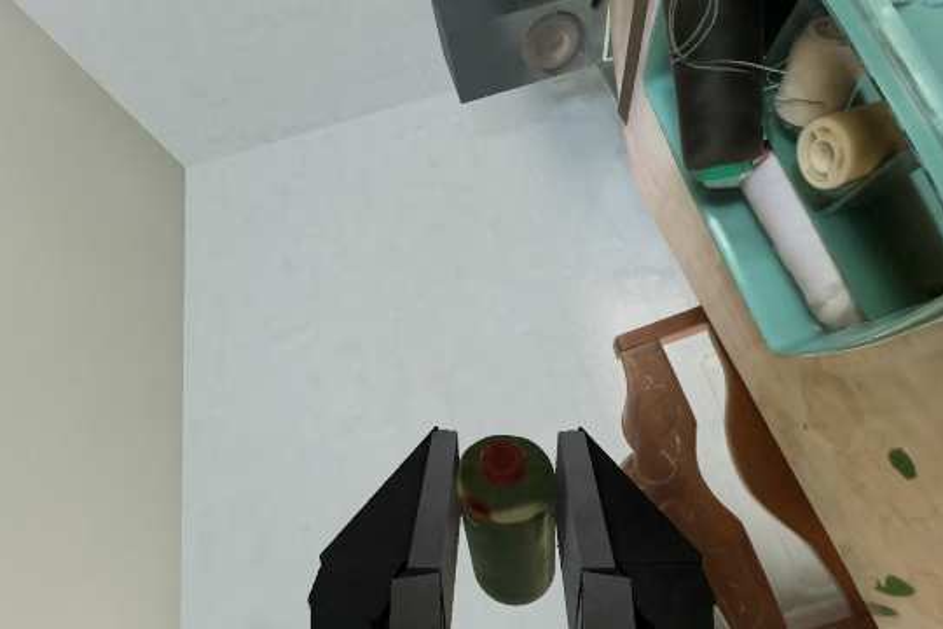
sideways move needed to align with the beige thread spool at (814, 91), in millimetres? Right 157 mm
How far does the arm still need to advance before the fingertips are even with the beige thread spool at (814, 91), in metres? About 0.176 m
